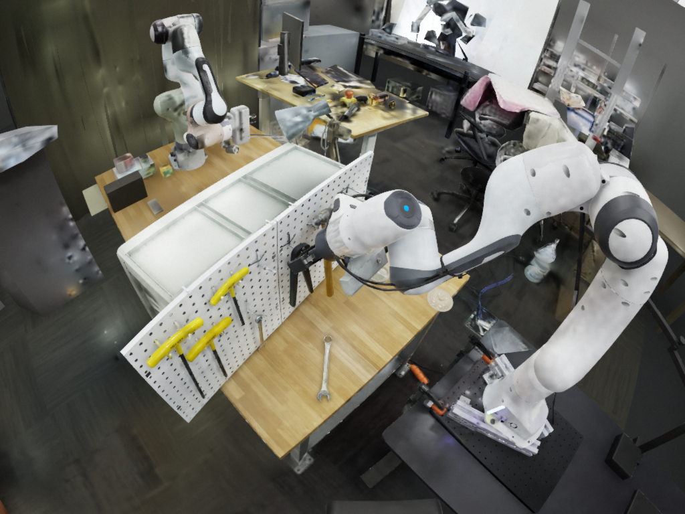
### At what distance from the camera does the round dish near [443, 303] appear?
About 1109 mm.

### At what distance from the camera does the silver wrench near [321, 394] appear?
About 864 mm.

### At what distance from the camera does pixel [326, 164] appear?
About 917 mm.

### At what distance from the camera does pixel [216, 478] appear?
About 1235 mm.

### At what distance from the camera does the desk lamp near [296, 118] appear?
About 916 mm.

### At what distance from the camera does pixel [75, 303] appear?
About 1686 mm.

